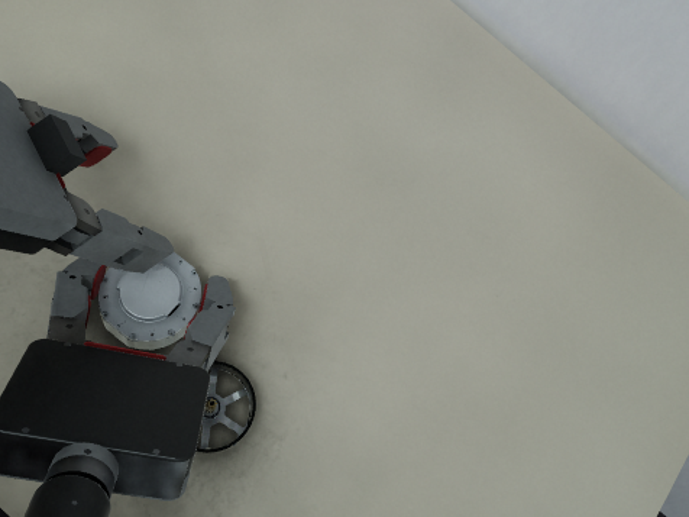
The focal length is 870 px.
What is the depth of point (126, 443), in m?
0.621
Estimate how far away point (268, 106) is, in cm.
101.9
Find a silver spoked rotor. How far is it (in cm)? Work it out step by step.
Location: (206, 433)
Edges: (222, 451), (236, 368)
Size in the image = √((236 - 222)² + (451 - 368)²) = 84 px
True size ≈ 7.8 cm
Depth = focal length · true size / size in the image = 870 · 7.8 / 84 = 80.8 cm
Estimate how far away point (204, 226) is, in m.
0.927
